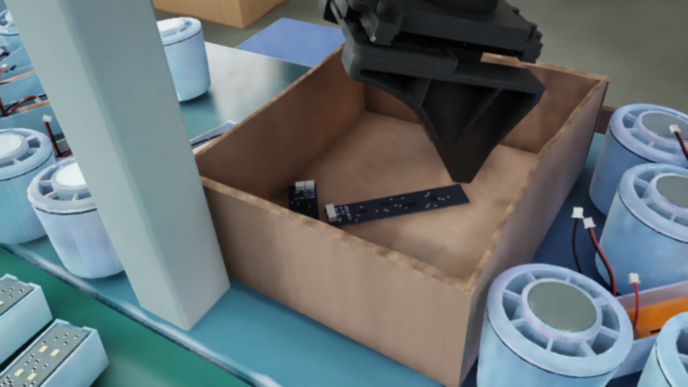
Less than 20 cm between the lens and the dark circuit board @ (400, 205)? No.
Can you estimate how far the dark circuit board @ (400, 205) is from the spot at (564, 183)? 10.4 cm.
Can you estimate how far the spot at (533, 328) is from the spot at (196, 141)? 26.9 cm.
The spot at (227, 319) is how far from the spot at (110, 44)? 16.6 cm.
